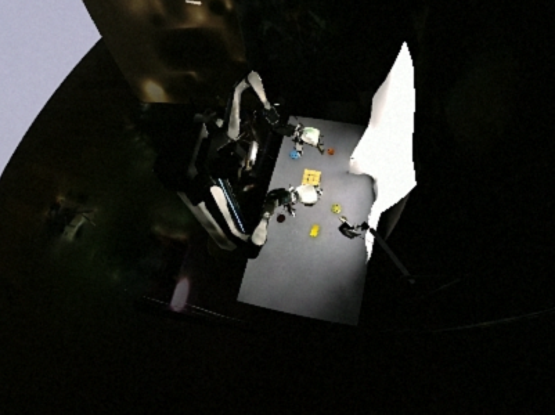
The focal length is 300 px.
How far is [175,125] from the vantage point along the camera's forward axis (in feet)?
4.074

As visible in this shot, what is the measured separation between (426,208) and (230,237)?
96.0cm

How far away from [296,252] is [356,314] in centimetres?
43.2

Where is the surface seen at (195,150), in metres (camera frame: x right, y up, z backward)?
(-0.338, 0.237, -1.188)

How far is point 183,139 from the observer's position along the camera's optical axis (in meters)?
1.203

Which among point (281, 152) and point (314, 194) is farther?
point (281, 152)

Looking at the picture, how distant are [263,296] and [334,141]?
998mm

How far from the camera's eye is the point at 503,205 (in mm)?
1098

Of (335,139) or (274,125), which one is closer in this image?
(274,125)

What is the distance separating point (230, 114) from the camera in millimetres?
1298

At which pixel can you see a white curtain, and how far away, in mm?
(371, 169), 1491 mm

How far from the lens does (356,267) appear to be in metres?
1.428

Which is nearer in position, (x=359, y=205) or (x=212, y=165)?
(x=212, y=165)

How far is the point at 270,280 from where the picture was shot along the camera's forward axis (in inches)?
57.00

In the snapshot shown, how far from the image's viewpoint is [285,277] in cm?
144.6

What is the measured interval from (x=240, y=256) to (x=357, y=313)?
977mm

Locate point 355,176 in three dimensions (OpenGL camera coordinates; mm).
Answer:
(440, 177, -1649)

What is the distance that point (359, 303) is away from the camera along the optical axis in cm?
135.0
